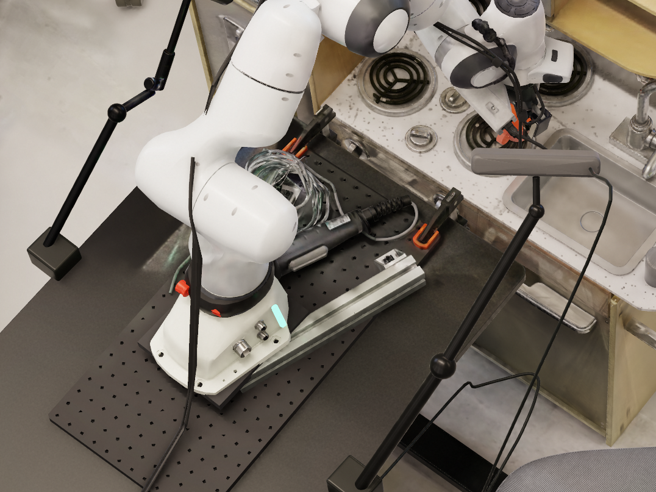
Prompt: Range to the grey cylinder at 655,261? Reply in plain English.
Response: The range from the camera to the grey cylinder at 655,261 is 374 centimeters.

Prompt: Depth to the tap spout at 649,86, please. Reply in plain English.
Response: Along the camera's viewing axis, the tap spout at 649,86 is 376 centimeters out.

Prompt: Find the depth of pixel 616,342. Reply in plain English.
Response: The distance from the camera to pixel 616,342 is 392 centimeters.

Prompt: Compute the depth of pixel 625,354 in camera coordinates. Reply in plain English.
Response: The photo places pixel 625,354 at a depth of 401 centimeters.

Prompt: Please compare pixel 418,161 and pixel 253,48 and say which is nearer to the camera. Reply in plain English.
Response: Of pixel 418,161 and pixel 253,48, the one in front from the camera's view is pixel 253,48.

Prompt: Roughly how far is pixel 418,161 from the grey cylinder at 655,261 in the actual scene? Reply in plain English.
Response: The straight-line distance between pixel 418,161 and the grey cylinder at 655,261 is 45 centimeters.

